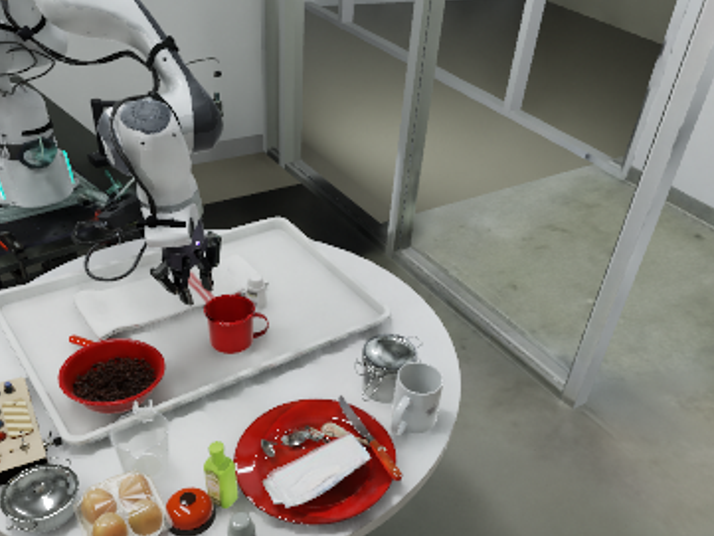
[request] Camera-wise, the wooden busy board at (x=4, y=424) or the red mug at (x=232, y=315), which is closer?
[a] the wooden busy board
[b] the red mug
[reply] [a] the wooden busy board
[request] Quick check: width of the red mug at (x=232, y=315)?
[a] 8 cm
[b] 16 cm
[c] 11 cm
[d] 23 cm
[reply] [c] 11 cm
[request] What depth would a depth sensor at the camera report for the folded towel at (x=317, y=477)?
[a] 102 cm
[b] 47 cm
[reply] [a] 102 cm
